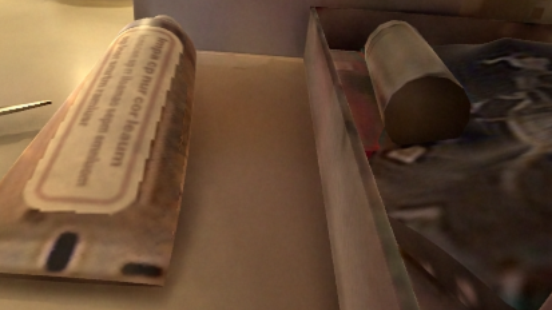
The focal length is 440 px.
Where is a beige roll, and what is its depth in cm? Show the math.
Pixel: (409, 62)
Edges: (374, 93), (451, 72)
Apparent size = √((451 - 374)² + (93 - 72)²) = 80 px
Physical size ≈ 1.9 cm
Depth = focal length × physical size / apparent size = 440 × 1.9 / 80 = 10.4 cm
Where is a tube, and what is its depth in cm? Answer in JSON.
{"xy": [139, 96], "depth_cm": 10.8}
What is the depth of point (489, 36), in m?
0.18
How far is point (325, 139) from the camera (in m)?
0.10
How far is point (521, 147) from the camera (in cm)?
8.4
